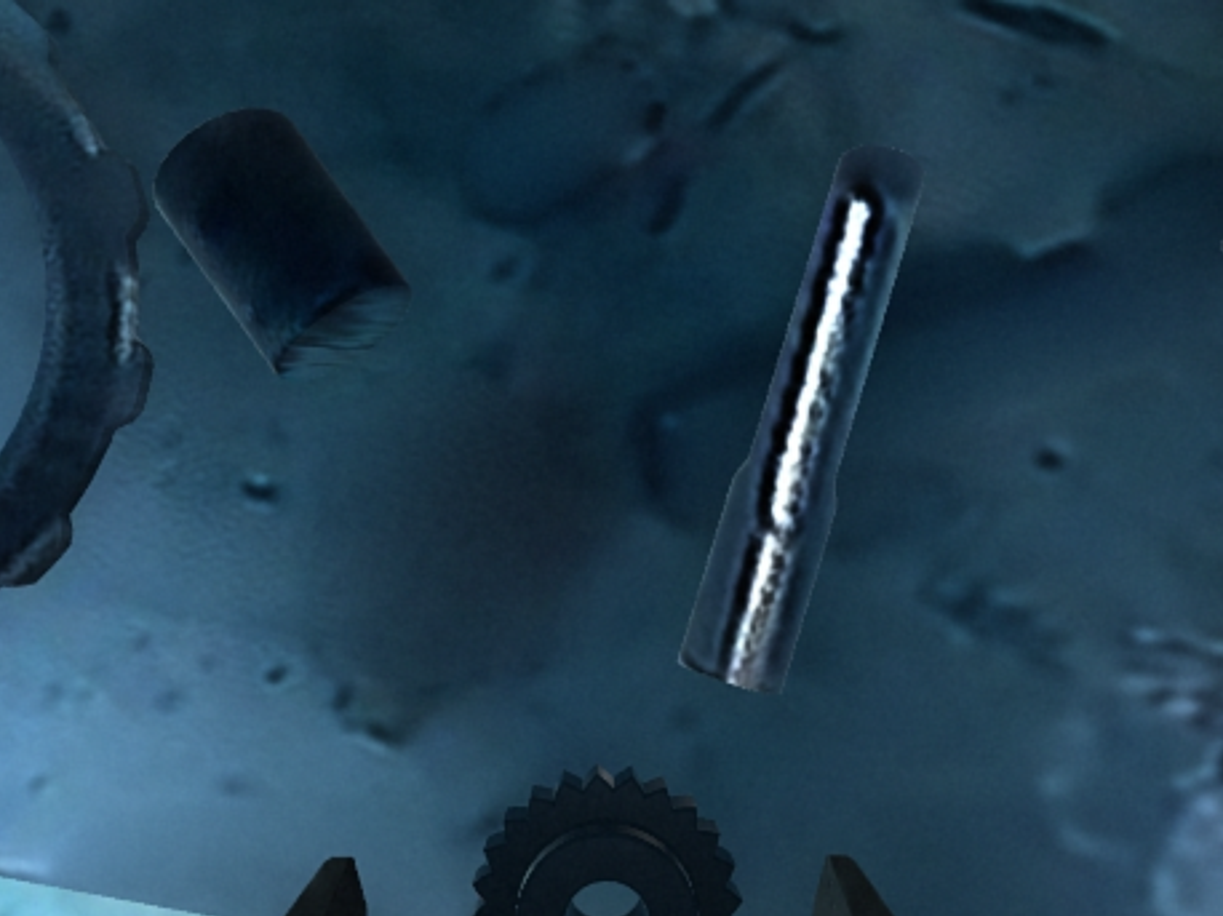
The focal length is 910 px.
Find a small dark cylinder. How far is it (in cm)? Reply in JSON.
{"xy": [297, 252], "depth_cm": 12.5}
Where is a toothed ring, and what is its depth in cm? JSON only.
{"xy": [4, 70], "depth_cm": 14.5}
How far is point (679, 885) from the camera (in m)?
0.128
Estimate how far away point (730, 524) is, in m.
0.135
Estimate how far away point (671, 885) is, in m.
0.128
